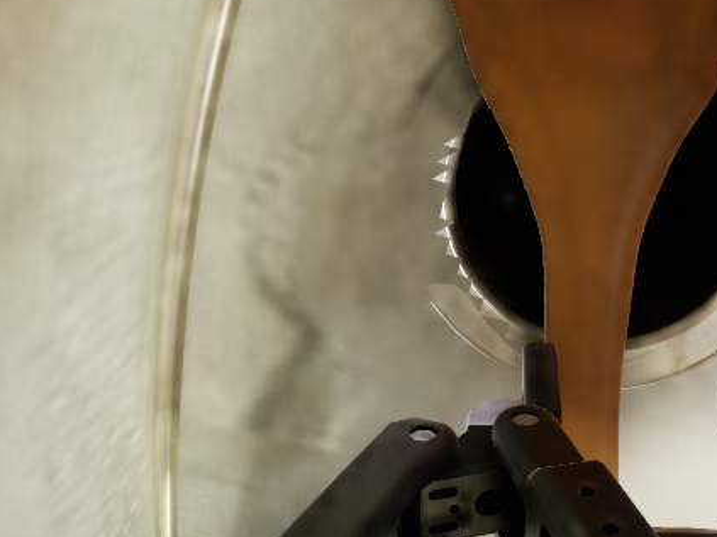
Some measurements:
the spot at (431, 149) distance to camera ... 173 mm
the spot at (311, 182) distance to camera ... 180 mm
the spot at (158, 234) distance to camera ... 178 mm
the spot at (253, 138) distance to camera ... 177 mm
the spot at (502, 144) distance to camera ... 184 mm
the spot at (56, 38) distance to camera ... 106 mm
